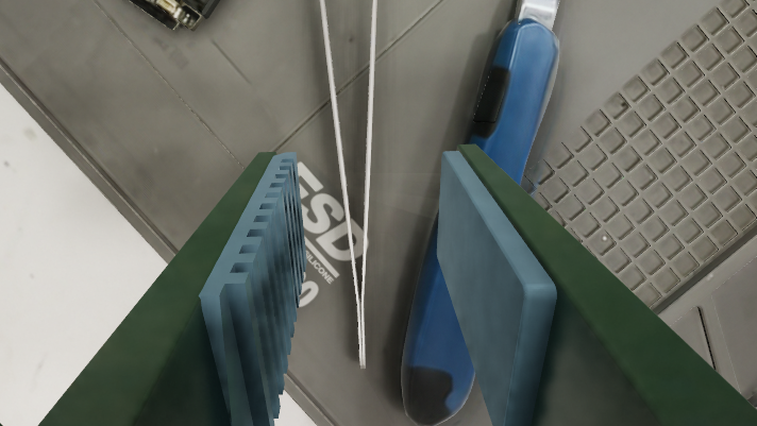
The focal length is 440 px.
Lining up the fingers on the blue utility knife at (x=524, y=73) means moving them 2 inches right and 1 inch up.
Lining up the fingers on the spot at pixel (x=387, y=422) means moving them 0 inches right and 4 inches down.
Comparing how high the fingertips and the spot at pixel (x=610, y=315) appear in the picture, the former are higher.
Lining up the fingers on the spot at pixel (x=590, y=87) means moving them 3 inches right and 0 inches up.
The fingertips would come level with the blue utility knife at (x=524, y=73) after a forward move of 2 inches.
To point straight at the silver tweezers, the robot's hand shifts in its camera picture up.
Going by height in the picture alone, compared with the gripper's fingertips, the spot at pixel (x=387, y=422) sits lower.
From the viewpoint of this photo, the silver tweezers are 5 inches away.
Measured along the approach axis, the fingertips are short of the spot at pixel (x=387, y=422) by 1 inch.
